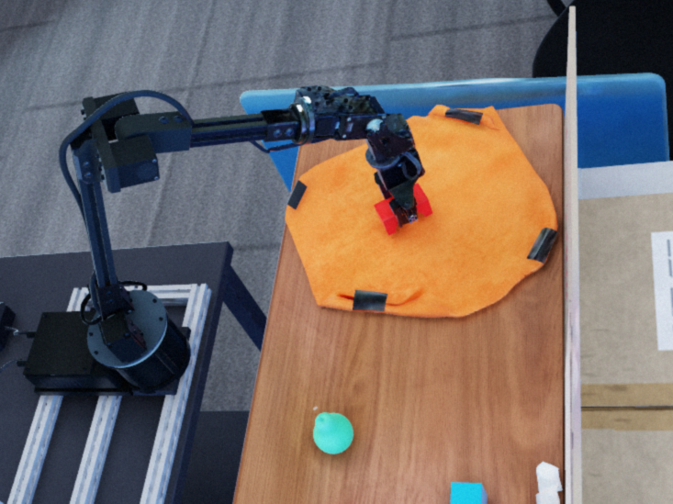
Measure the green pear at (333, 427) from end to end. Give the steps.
Actual size ≈ 4.1 cm
Opposite edges: (333, 413), (333, 453)
Apparent size = 453 - 413 = 40 px
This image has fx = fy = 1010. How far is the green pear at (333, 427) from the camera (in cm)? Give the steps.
Distance from the camera = focal length * actual size / apparent size = 1010 * 4.1 / 40 = 103.5 cm
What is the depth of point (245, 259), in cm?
215.7
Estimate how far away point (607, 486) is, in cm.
92.0
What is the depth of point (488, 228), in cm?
114.9
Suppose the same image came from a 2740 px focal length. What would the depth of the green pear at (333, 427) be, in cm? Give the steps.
Distance from the camera = focal length * actual size / apparent size = 2740 * 4.1 / 40 = 280.8 cm
